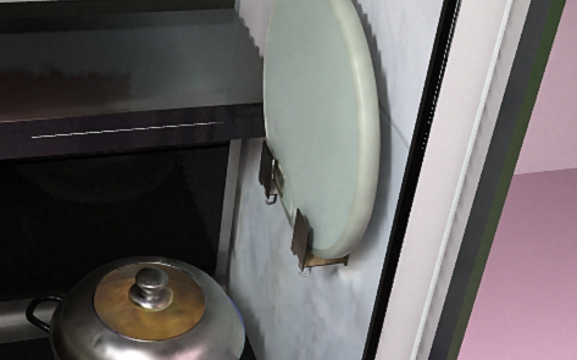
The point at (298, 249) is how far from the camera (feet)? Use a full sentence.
The distance between the lens and the point at (298, 249) is 4.4 feet.
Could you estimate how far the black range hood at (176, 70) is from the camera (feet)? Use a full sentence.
The photo places the black range hood at (176, 70) at a depth of 5.0 feet.
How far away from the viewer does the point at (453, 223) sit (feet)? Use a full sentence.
Measured from the camera, the point at (453, 223) is 4.0 feet away.
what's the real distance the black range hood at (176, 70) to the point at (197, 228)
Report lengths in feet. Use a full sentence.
The distance of the black range hood at (176, 70) from the point at (197, 228) is about 1.2 feet.
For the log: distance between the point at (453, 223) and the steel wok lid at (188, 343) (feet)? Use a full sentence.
The actual distance between the point at (453, 223) and the steel wok lid at (188, 343) is close to 1.5 feet.
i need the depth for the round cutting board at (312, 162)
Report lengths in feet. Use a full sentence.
The camera sees the round cutting board at (312, 162) at a depth of 4.3 feet.
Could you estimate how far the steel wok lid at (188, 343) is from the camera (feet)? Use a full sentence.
The z-distance from the camera to the steel wok lid at (188, 343) is 4.9 feet.
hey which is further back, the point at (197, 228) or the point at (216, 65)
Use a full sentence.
Of the point at (197, 228) and the point at (216, 65), the one farther from the camera is the point at (197, 228).
